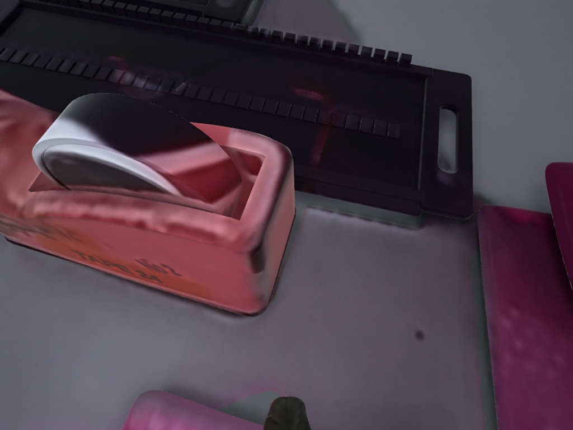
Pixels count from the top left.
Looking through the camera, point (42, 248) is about 8.8 inches away.
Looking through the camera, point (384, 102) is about 11.0 inches away.
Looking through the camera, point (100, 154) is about 5.3 inches away.
